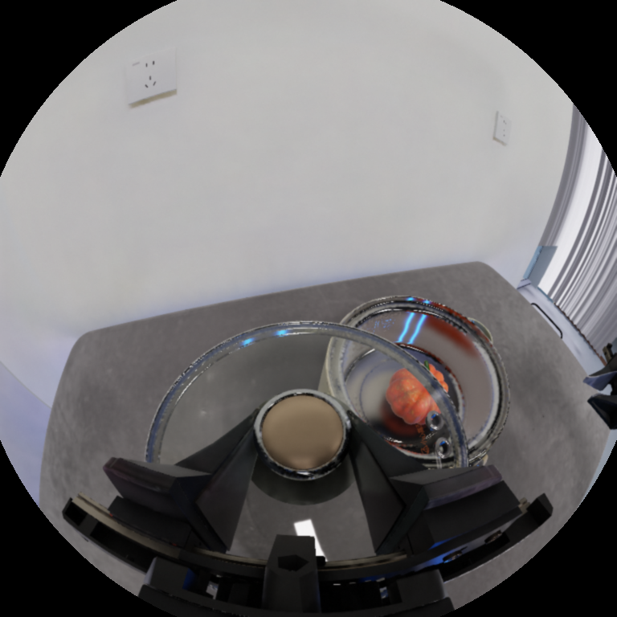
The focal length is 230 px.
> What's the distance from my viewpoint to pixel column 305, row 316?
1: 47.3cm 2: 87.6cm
1: 47.3cm
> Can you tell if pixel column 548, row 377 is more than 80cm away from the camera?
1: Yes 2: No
2: No
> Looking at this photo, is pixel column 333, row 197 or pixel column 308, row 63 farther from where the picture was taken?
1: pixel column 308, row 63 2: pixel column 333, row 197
2: pixel column 333, row 197
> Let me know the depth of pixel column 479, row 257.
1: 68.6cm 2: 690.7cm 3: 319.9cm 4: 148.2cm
1: 68.6cm
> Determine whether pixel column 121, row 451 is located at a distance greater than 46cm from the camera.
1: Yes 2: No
2: No
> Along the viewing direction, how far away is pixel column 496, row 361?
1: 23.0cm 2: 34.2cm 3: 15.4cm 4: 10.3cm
1: 23.0cm
